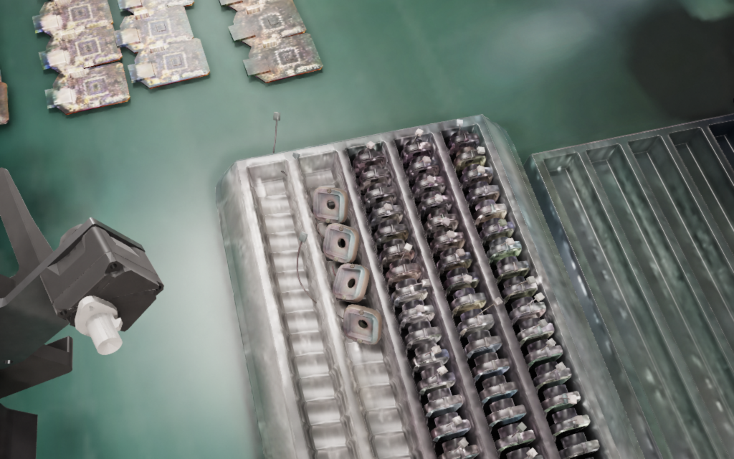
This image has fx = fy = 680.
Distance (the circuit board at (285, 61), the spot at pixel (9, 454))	395 millimetres
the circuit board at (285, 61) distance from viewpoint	564 millimetres
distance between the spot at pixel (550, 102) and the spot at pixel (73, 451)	438 millimetres
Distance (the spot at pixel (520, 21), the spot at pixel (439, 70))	96 millimetres
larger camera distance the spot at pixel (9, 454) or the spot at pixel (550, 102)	the spot at pixel (550, 102)
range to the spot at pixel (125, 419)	436 millimetres
